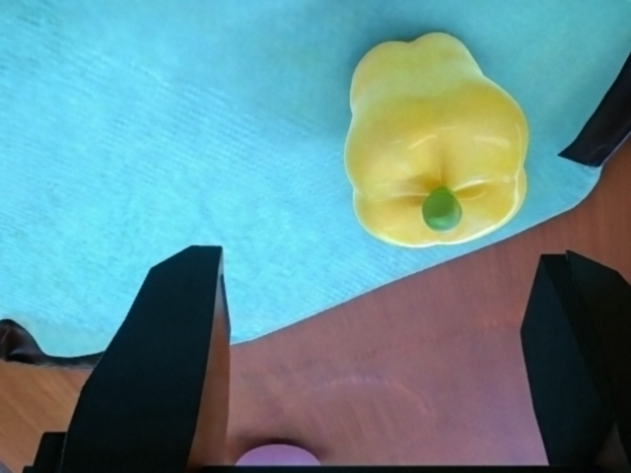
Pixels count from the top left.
Q: Could you estimate how far the yellow bell pepper seen at <413, 168> is from the camera?
A: I'd say 0.171 meters.
Q: For my depth test, please say which of the surface at <21, 316> and the surface at <494, 150> is the farther object.
A: The surface at <21, 316> is more distant.
Q: Where along the depth axis is the surface at <123, 376>, counting from the camera?
A: 0.094 meters or so.
